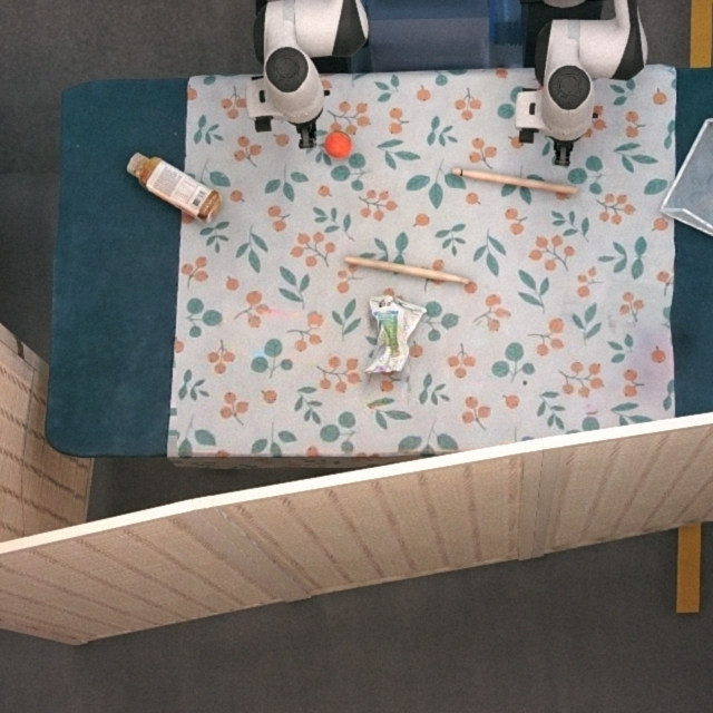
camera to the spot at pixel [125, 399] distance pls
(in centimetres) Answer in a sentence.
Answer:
I'd estimate 390cm.
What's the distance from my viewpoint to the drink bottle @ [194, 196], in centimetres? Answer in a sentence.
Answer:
It's about 390cm away.
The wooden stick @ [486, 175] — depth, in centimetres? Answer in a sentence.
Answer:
It's 392cm away.
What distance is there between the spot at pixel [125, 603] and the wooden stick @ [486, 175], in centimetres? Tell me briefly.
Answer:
Just about 104cm.
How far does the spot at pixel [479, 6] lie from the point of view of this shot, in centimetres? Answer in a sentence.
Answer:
The camera is 408cm from the spot at pixel [479, 6].
